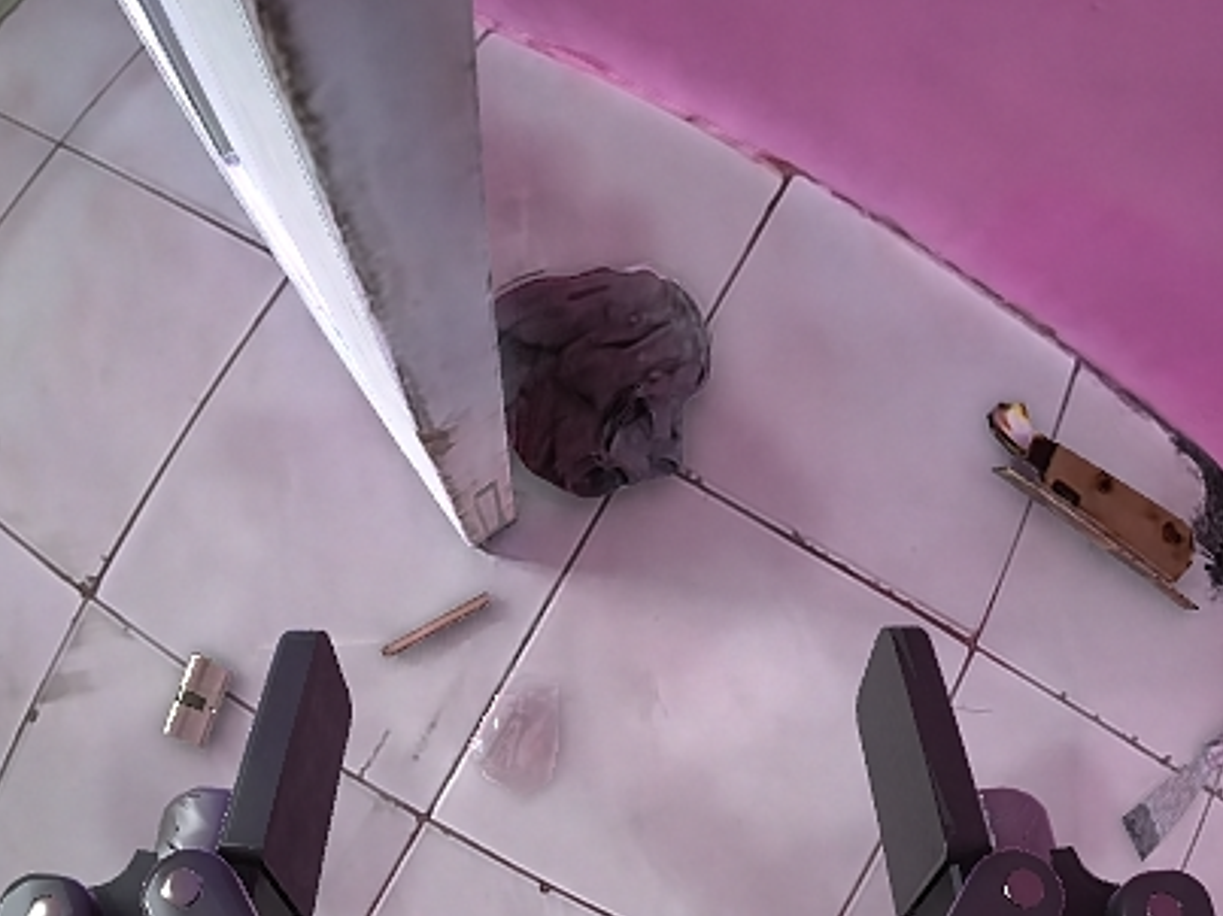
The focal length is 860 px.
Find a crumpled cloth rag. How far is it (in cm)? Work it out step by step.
Pixel: (605, 426)
Edge pixels: (596, 266), (617, 491)
Size in the image = √((617 − 596)² + (491 − 266)²) = 226 px
True size ≈ 16.8 cm
Depth = focal length × true size / size in the image = 860 × 16.8 / 226 = 63.9 cm
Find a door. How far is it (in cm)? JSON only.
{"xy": [335, 144], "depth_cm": 13.8}
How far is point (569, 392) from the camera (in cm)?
58.6
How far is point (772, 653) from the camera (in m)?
0.599
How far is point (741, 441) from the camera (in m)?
0.627
